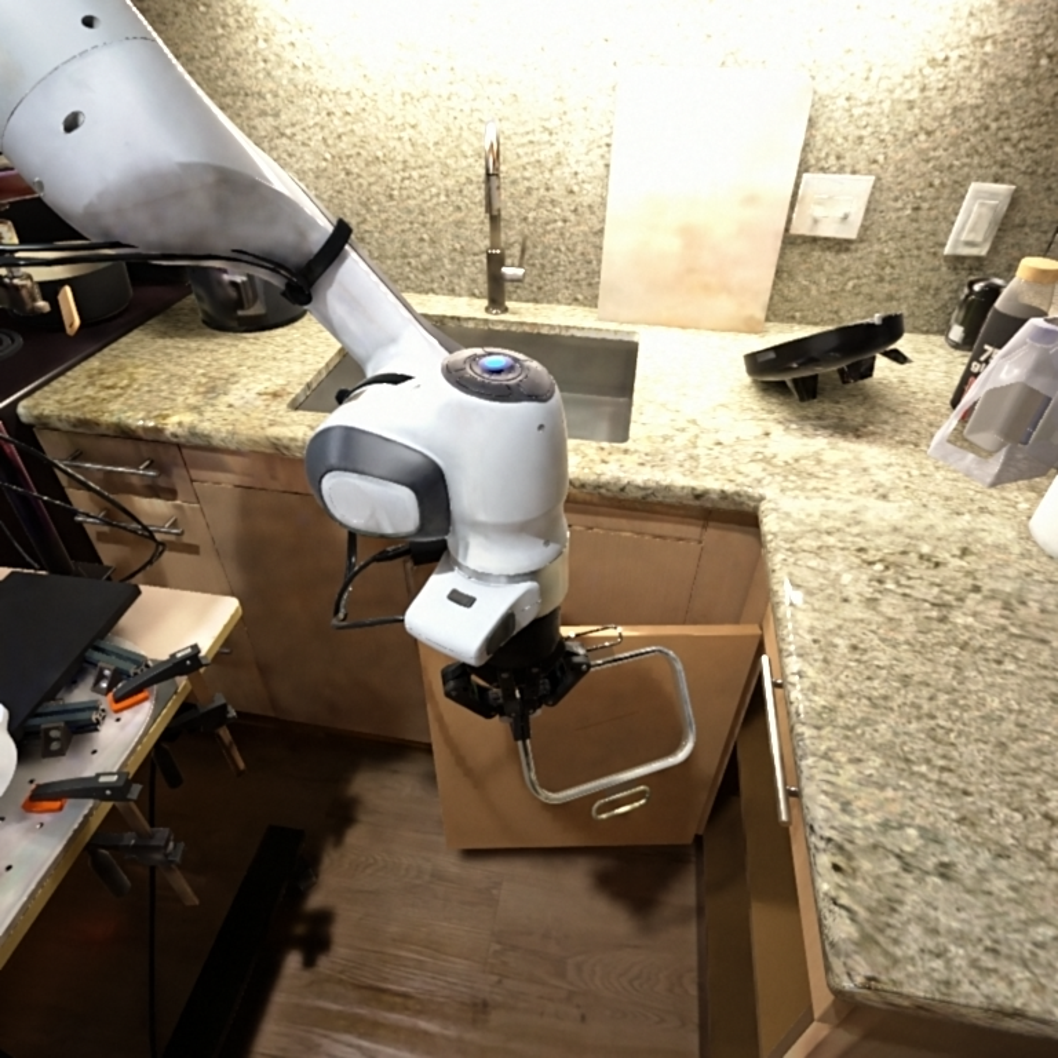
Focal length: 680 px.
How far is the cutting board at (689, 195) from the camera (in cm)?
118.7
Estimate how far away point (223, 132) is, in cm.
39.3
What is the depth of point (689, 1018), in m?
1.16
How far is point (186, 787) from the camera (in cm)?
147.3
